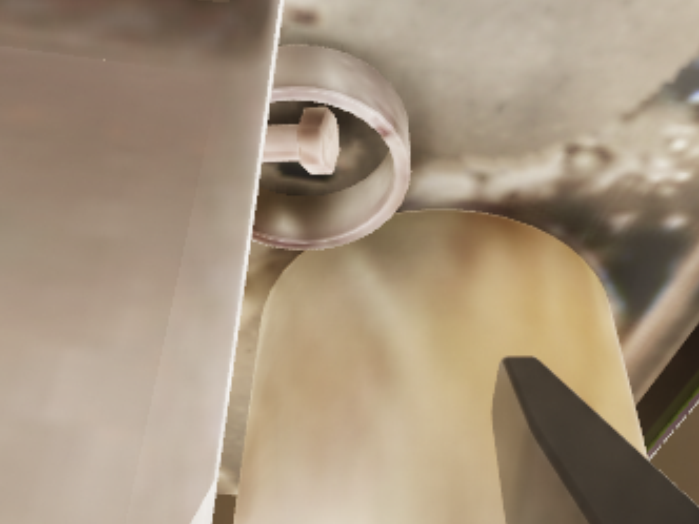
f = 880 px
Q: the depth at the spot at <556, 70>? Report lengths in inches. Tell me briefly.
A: 5.4 inches.
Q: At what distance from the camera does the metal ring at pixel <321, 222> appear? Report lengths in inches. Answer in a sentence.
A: It's roughly 6.0 inches from the lens.
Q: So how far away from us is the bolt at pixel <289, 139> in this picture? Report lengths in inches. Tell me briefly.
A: 5.4 inches or so.
